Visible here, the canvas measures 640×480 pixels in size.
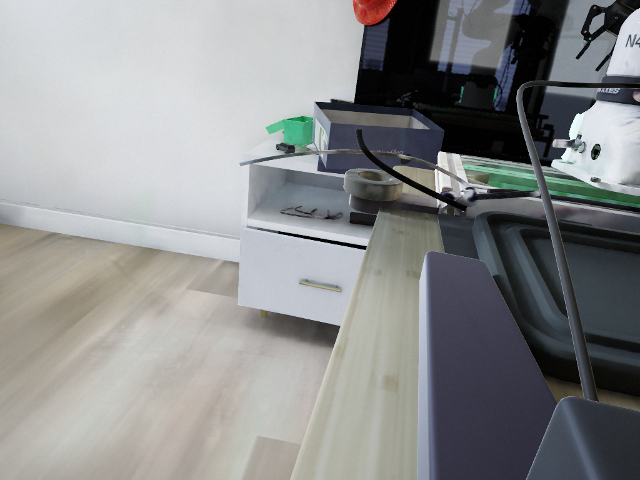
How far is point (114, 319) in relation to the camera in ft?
4.892

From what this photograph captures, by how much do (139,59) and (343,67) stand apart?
78.3 centimetres

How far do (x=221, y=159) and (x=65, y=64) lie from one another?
705mm

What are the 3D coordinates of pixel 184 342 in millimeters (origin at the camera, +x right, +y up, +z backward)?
(-429, -325, -1415)

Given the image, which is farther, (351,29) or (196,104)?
(196,104)

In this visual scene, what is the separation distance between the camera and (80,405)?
1.142 metres

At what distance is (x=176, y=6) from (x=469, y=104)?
1.092 metres

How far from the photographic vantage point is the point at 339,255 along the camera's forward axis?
1331mm

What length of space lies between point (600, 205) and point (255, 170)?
3.271 ft

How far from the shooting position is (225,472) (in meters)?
1.008

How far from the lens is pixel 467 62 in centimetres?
134.6

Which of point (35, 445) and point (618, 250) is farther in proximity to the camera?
point (35, 445)

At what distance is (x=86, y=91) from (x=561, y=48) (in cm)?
170.1

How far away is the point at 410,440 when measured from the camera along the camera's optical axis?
0.246 meters

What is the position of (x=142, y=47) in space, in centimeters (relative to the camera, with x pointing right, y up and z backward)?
(-67.0, 72.7, -168.9)

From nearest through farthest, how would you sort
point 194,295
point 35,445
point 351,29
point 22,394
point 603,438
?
1. point 603,438
2. point 35,445
3. point 22,394
4. point 351,29
5. point 194,295

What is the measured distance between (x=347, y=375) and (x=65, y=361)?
1.267 metres

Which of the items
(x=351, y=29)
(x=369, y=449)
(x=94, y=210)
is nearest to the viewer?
(x=369, y=449)

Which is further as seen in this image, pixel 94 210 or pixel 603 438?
pixel 94 210

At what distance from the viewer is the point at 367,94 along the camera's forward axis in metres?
1.426

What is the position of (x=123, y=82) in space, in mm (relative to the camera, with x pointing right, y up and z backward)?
(-768, 614, -1751)

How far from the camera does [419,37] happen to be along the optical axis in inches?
52.95

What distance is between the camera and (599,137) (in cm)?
63.6
